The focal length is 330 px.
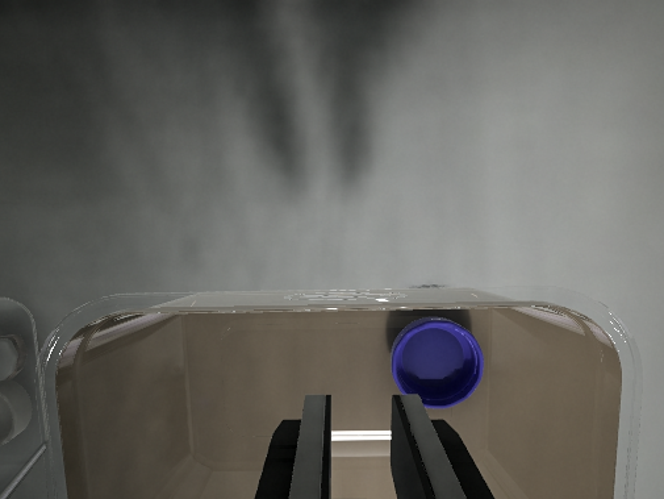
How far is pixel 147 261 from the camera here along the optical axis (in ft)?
0.502

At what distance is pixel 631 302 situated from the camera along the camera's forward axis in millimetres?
151

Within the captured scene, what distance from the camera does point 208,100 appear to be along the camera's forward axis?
14.5cm

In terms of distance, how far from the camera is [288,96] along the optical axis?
14.4 centimetres

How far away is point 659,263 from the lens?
0.149 m

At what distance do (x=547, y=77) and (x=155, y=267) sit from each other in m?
0.194

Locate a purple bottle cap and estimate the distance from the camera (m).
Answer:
(442, 367), 0.151 m

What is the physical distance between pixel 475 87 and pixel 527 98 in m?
0.023

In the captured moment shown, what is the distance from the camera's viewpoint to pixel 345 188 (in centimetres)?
14.8

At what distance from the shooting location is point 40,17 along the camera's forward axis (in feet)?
0.467

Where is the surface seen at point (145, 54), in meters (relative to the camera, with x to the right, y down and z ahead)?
(-0.081, -0.085, 0.143)

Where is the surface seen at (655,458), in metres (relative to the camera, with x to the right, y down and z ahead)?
(0.156, 0.101, 0.159)

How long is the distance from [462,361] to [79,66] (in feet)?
0.705

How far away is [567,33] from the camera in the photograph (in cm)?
14.0

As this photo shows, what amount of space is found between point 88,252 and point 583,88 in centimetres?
23.2
